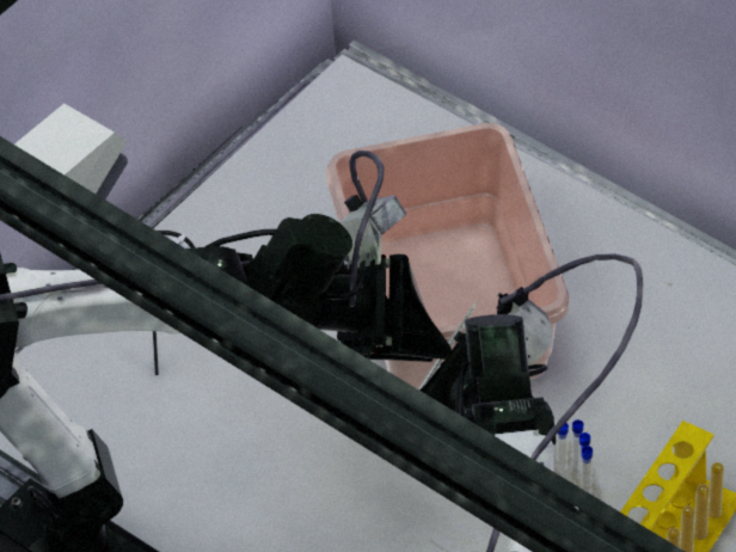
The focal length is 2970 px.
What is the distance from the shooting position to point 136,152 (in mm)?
3444

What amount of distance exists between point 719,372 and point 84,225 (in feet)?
4.31

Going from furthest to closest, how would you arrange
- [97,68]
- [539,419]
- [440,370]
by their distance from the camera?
[97,68]
[440,370]
[539,419]

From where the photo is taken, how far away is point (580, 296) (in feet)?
11.04

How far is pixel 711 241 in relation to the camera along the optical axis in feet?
11.27

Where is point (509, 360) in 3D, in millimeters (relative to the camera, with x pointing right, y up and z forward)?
(133, -79, 2781)

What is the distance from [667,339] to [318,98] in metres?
0.56

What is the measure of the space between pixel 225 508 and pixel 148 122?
19.79 inches

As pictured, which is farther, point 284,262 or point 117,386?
point 117,386

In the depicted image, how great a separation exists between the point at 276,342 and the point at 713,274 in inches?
55.46

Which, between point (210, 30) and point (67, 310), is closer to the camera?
point (67, 310)

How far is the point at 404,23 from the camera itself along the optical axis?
3.58m

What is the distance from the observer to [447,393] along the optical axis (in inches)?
113.88

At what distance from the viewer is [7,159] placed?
85.40 inches

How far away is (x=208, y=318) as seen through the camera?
2.07 m

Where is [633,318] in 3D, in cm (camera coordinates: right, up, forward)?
(24.2, -3.9, 270.3)

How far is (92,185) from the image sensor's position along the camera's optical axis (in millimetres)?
2187
